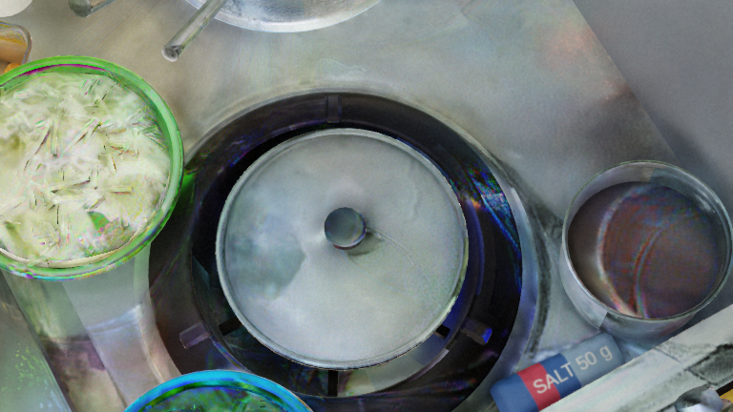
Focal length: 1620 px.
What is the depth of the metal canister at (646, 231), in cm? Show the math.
Real size ≈ 18.1 cm
Opposite edges: (646, 160), (646, 339)
Apparent size = 339 − 160 = 179 px
Depth = focal length × real size ÷ apparent size = 1620 × 18.1 ÷ 179 = 163.8 cm
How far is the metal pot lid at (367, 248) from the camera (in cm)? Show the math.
Real size ≈ 25.0 cm
Opposite edges: (214, 248), (468, 248)
Apparent size = 468 − 214 = 254 px
Depth = focal length × real size ÷ apparent size = 1620 × 25.0 ÷ 254 = 159.4 cm
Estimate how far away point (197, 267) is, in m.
1.669
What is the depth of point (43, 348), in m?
1.670
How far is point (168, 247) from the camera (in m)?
1.660
